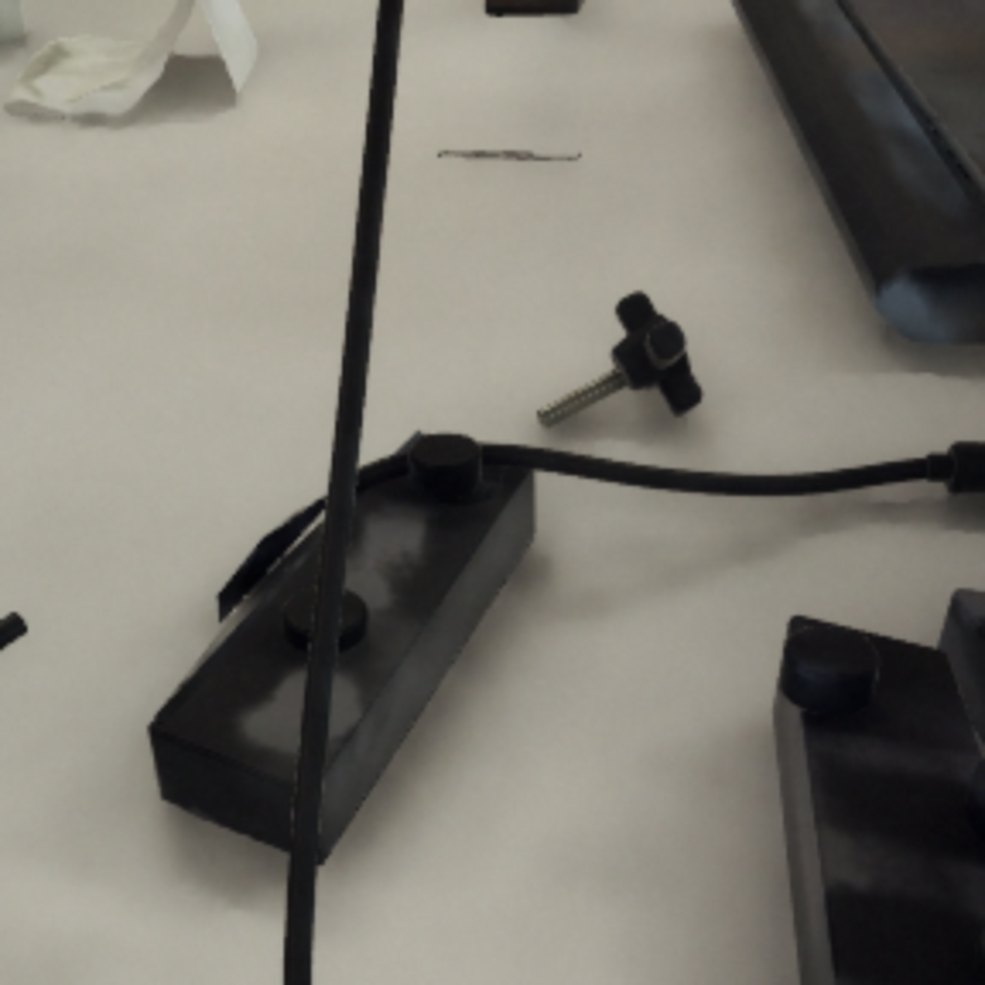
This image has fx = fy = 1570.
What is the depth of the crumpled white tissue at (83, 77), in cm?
76.3
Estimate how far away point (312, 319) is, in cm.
53.1
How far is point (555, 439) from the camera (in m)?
0.452
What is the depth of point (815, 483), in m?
0.405
